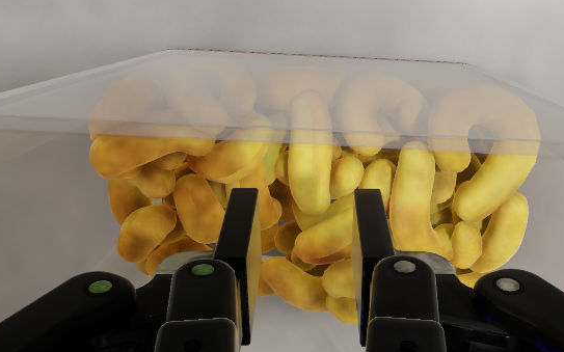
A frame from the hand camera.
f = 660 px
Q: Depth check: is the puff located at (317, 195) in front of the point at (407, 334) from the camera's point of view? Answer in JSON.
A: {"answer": false}
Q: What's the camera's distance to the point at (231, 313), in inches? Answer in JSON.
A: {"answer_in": 4.5}
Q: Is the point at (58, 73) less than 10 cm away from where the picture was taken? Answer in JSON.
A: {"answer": false}
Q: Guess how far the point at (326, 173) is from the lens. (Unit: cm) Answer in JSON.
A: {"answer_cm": 21.9}
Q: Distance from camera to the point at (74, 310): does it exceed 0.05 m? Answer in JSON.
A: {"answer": true}
